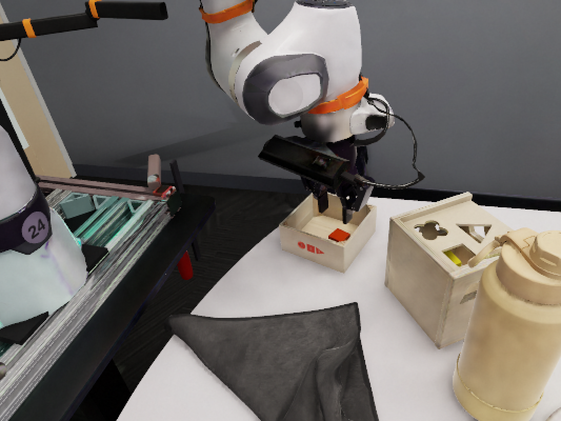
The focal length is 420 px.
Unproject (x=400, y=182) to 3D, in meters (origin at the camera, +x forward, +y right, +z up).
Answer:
(2.052, 0.586, 0.137)

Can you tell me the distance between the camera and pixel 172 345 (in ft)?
2.074

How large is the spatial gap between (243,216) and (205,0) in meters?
1.653

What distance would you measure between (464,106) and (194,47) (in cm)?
122.4

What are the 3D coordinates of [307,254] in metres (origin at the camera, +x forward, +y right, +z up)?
(0.750, 0.049, -0.078)

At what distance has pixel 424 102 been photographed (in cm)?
178.9

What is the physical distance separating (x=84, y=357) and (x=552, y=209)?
2.043m

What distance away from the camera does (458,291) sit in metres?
0.523

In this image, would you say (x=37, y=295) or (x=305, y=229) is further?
(x=305, y=229)

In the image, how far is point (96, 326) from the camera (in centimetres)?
55.3

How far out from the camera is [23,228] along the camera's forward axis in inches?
18.53

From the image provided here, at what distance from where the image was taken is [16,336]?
49.1 centimetres

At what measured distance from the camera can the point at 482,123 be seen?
1.776 m

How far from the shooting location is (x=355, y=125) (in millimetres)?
575

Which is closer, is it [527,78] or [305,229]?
[305,229]

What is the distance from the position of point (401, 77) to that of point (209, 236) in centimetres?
112.5

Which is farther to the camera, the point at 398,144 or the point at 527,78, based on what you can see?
the point at 398,144
